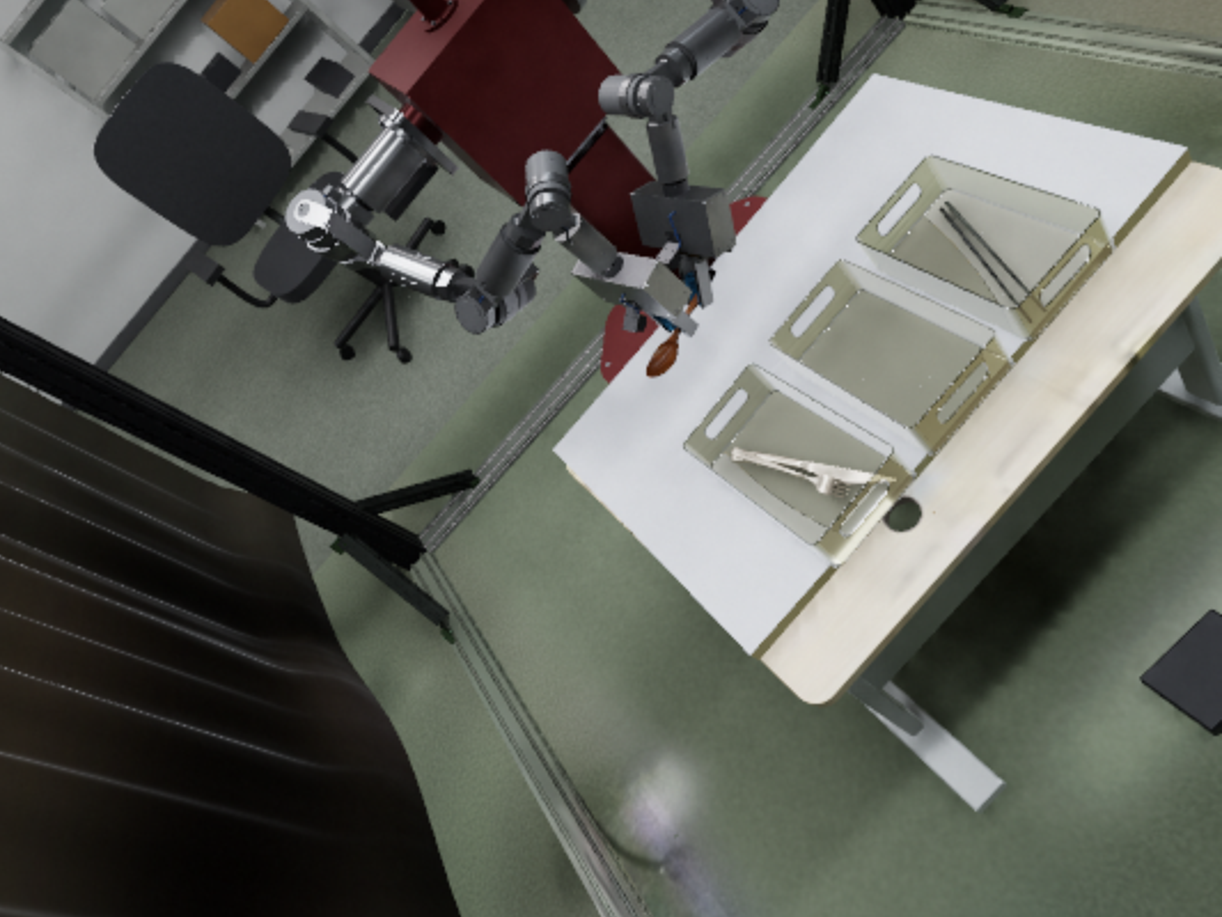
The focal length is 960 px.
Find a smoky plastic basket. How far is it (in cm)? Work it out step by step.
Position in the image: (1053, 237)
Endpoints: (891, 194), (1084, 284)
Apparent size = √((1084 − 891)² + (284 − 194)²) = 213 px
Real size ≈ 27.2 cm
Distance = focal length × real size / apparent size = 960 × 27.2 / 213 = 122.6 cm
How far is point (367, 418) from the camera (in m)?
3.184
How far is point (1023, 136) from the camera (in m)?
1.316
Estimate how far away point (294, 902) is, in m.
1.755
